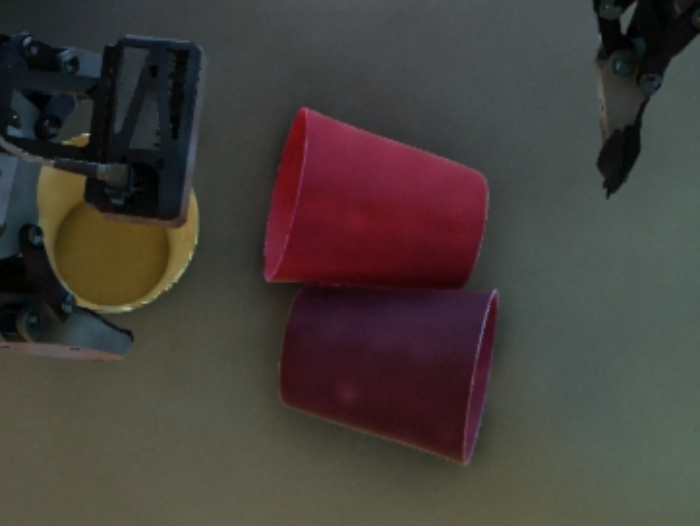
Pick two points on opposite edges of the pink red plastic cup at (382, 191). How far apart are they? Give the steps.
Actual span ≈ 6.4 cm
Edge pixels: (364, 285), (392, 141)
Span in the image = √((392 - 364)² + (285 - 141)²) = 147 px
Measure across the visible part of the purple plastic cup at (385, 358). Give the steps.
Actual span ≈ 6.4 cm
Edge pixels: (372, 434), (398, 288)
Span in the image = √((398 - 372)² + (434 - 288)²) = 148 px
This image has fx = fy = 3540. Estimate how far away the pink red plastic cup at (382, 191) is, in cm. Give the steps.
Depth = focal length · actual span / span in the image = 3540 · 6.4 / 147 = 154.1 cm
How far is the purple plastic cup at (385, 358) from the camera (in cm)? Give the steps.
Depth = focal length · actual span / span in the image = 3540 · 6.4 / 148 = 153.1 cm
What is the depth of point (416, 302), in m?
1.522
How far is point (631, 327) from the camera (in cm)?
157.9
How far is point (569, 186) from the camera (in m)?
1.586
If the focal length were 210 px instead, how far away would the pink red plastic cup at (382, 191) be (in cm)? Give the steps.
Depth = focal length · actual span / span in the image = 210 · 6.4 / 147 = 9.1 cm
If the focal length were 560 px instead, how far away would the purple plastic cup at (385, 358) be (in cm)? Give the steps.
Depth = focal length · actual span / span in the image = 560 · 6.4 / 148 = 24.2 cm
